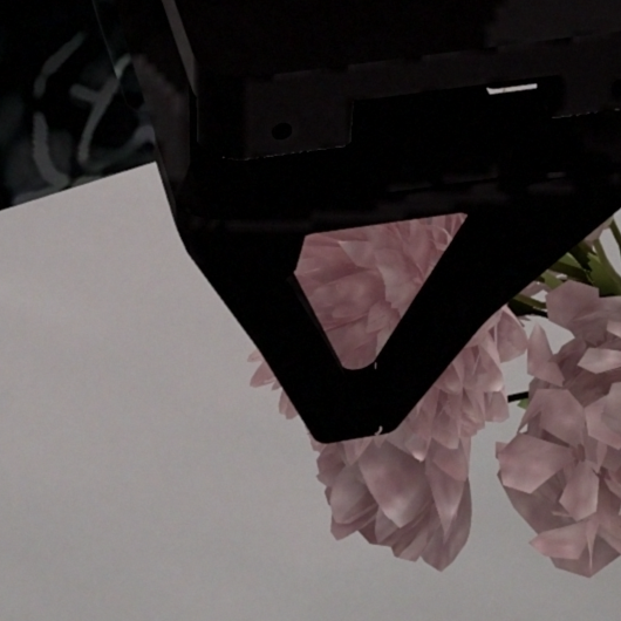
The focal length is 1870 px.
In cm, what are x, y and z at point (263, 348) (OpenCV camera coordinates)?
(-0.7, 0.6, 28.6)

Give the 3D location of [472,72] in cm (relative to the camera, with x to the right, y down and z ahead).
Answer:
(2.0, -3.0, 23.2)

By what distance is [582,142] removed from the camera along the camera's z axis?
263 mm

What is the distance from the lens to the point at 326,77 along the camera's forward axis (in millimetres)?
227

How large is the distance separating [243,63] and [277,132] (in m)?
0.011

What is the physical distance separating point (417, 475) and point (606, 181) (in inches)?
3.68

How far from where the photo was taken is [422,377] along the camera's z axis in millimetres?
306

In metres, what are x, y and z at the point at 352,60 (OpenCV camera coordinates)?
(0.005, -0.030, 0.227)

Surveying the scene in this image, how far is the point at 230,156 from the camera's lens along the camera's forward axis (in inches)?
9.14

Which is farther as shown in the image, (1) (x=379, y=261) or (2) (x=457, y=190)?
(1) (x=379, y=261)

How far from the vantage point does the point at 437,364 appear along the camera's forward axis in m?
0.304

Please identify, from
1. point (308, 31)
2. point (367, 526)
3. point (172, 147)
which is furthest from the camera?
point (367, 526)

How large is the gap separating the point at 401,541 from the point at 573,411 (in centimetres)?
5.0

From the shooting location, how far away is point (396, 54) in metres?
0.228

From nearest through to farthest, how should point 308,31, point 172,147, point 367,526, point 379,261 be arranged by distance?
point 308,31
point 172,147
point 379,261
point 367,526

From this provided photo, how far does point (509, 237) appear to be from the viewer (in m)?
0.277

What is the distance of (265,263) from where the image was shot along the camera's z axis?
0.257 m

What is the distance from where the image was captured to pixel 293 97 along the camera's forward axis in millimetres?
228

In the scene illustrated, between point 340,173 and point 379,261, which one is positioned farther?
point 379,261

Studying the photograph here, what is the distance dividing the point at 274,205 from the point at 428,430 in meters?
0.088

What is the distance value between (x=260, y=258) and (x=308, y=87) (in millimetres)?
36

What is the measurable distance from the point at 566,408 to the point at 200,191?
0.338 feet

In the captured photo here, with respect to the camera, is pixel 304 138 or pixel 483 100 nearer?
pixel 304 138
